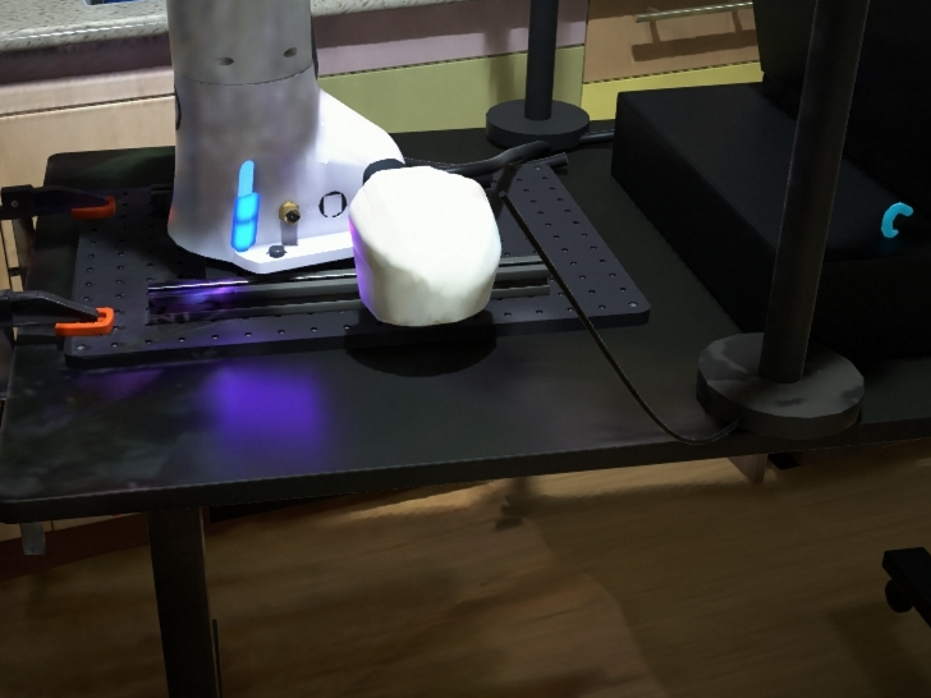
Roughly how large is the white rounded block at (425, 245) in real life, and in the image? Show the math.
Real size ≈ 11.3 cm
Edges: (414, 167), (438, 324)
Size in pixels = √((438 - 414)² + (324 - 167)²) = 159 px
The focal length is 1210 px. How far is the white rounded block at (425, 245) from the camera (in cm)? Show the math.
Depth = focal length · real size / size in pixels = 1210 · 11.3 / 159 = 86.0 cm
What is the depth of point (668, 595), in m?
1.792
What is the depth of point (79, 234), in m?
1.113
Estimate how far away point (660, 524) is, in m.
1.932
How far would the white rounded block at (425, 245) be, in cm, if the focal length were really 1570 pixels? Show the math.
Depth = focal length · real size / size in pixels = 1570 · 11.3 / 159 = 111.6 cm
